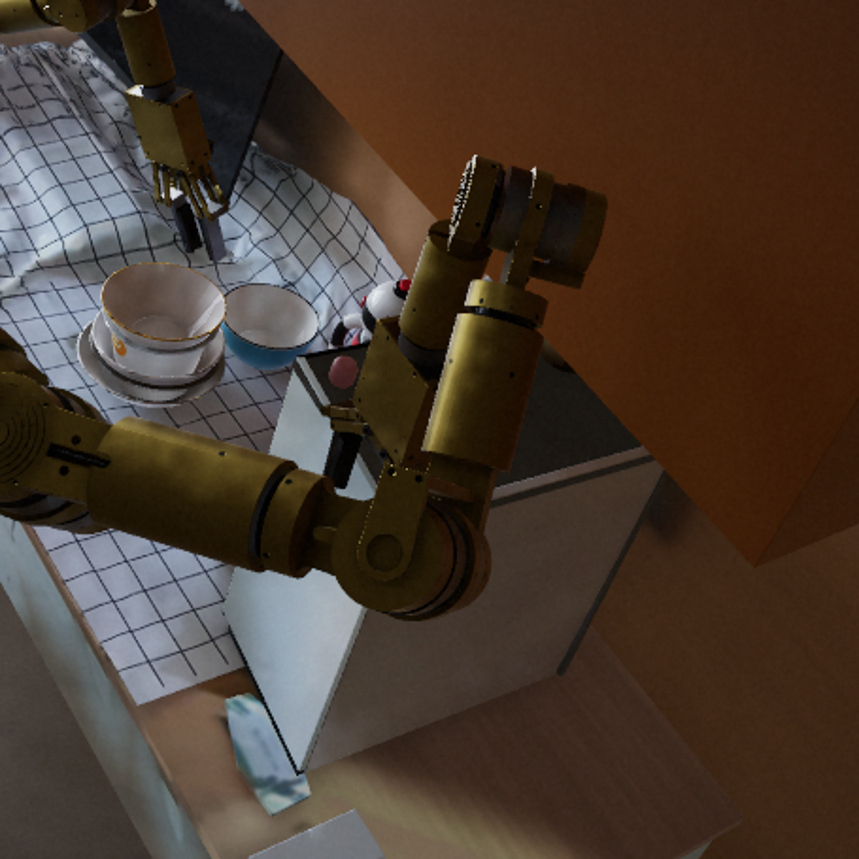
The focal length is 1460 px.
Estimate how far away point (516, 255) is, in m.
1.06
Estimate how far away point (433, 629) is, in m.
1.49
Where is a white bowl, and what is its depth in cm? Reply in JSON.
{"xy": [189, 308], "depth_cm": 191.0}
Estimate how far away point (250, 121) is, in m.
2.03
